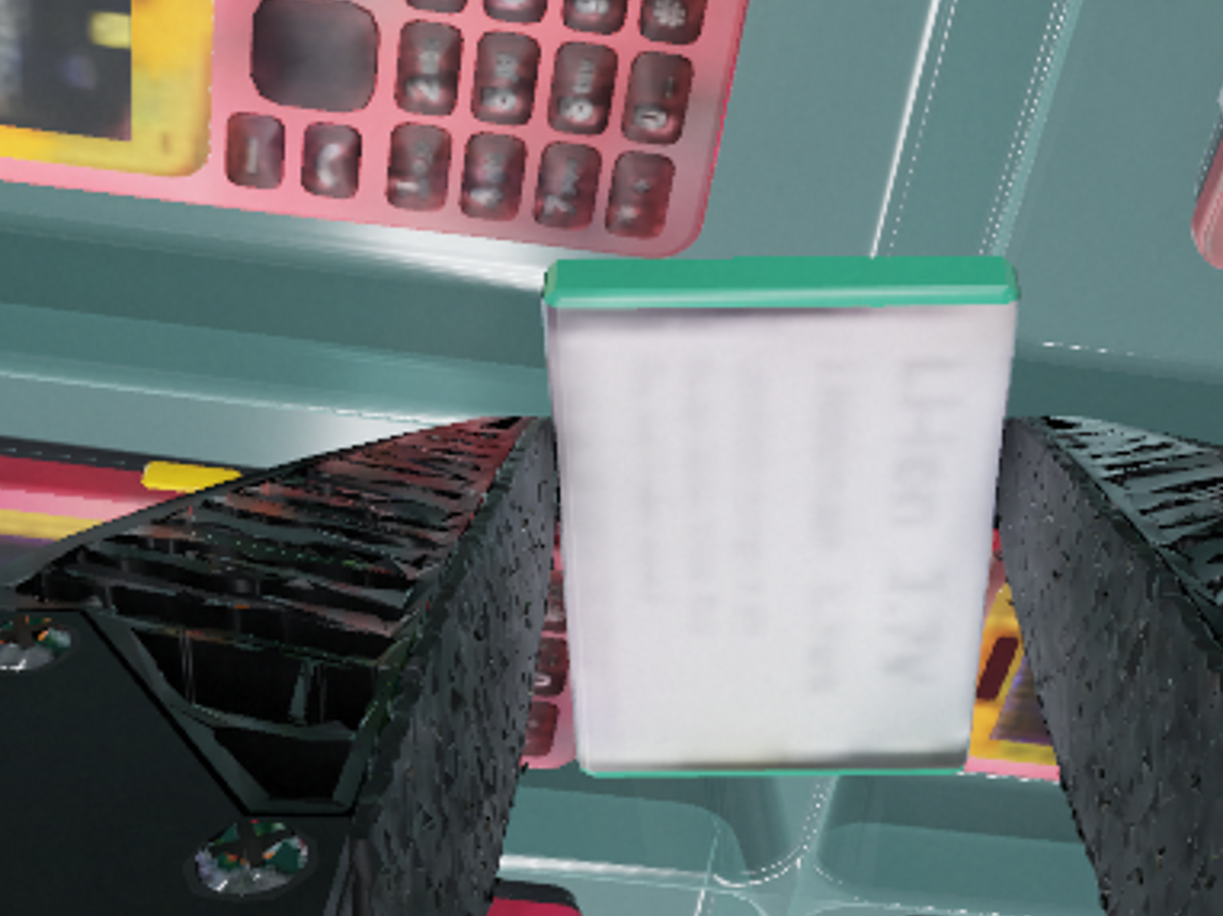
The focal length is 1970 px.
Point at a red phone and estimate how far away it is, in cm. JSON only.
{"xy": [561, 116], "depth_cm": 23.4}
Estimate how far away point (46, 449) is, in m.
0.278
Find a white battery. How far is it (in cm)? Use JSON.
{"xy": [741, 629], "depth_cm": 16.3}
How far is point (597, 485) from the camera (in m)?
0.153
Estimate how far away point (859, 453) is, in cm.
15.1
